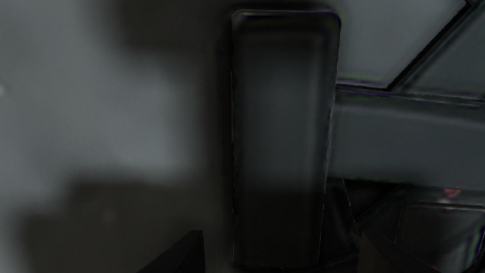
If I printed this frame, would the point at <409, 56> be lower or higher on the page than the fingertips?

Higher.

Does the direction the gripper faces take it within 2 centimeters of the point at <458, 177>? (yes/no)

No.

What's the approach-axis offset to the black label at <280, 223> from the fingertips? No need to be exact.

0.01 meters.

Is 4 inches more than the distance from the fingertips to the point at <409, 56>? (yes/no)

Yes.

